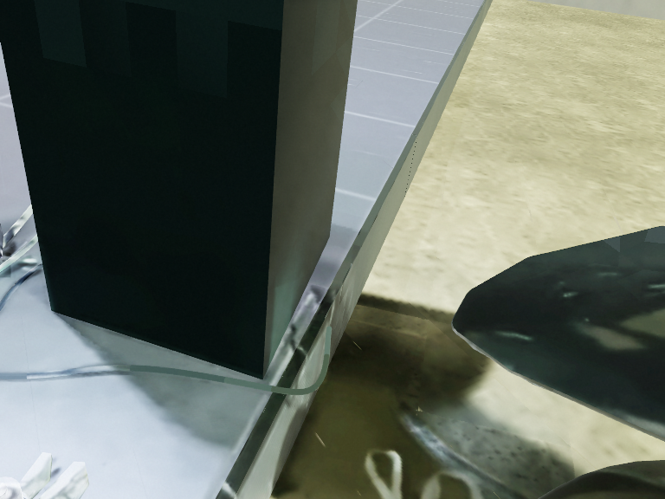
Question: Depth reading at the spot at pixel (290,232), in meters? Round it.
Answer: 0.56 m

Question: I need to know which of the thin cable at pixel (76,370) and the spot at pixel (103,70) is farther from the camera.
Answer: the thin cable at pixel (76,370)

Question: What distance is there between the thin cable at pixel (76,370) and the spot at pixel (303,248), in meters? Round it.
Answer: 0.26 m

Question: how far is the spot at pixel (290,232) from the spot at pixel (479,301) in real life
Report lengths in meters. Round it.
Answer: 0.21 m

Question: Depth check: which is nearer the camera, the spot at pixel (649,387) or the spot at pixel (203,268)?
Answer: the spot at pixel (649,387)

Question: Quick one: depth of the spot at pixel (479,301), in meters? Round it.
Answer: 0.42 m

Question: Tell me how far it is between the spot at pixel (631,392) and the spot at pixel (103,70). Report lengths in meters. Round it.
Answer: 0.44 m

